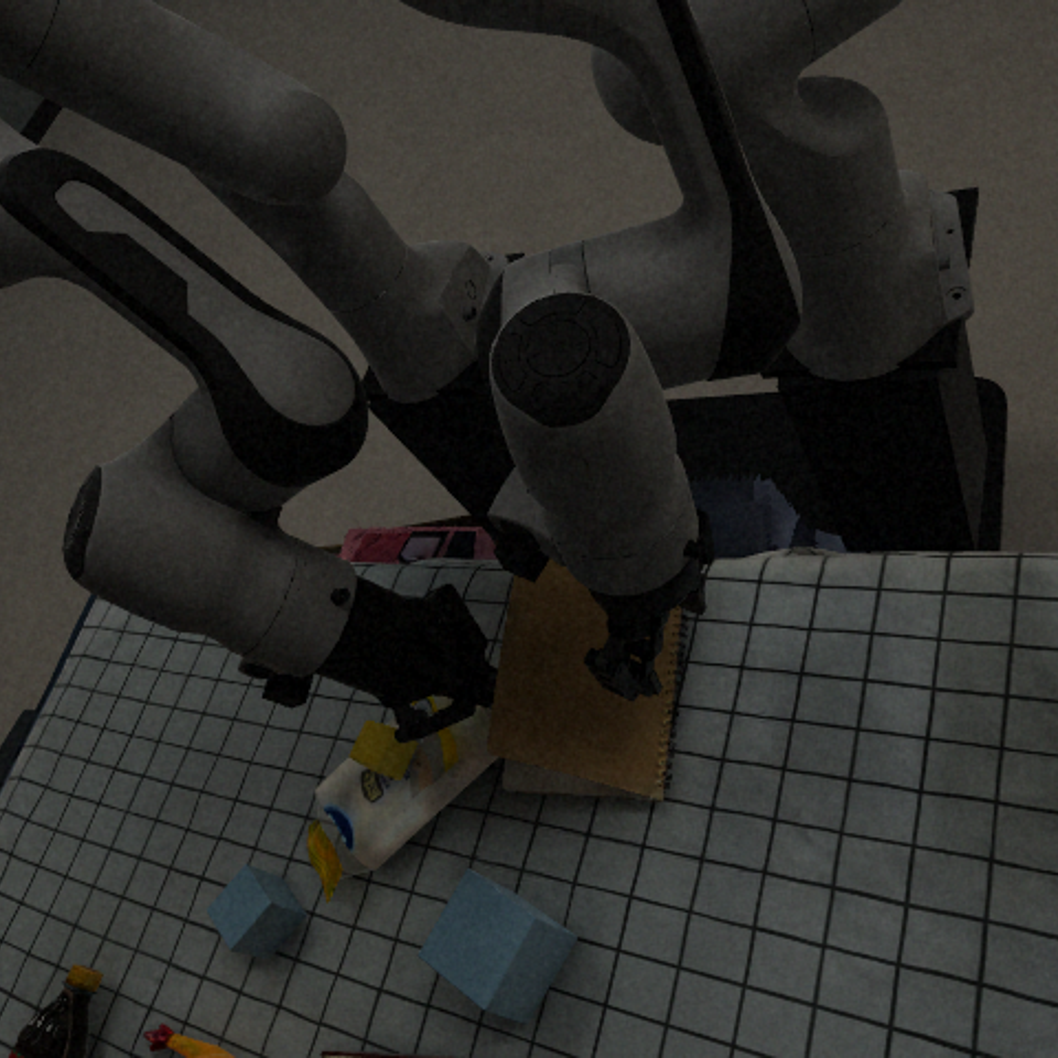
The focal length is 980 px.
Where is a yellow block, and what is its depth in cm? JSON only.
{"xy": [395, 759], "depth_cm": 80.8}
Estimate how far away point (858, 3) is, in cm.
62.1
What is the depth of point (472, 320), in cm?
112.5
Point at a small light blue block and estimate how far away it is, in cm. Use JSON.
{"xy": [263, 909], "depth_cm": 81.2}
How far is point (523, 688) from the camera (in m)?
0.76
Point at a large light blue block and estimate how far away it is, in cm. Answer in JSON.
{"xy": [490, 937], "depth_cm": 68.9}
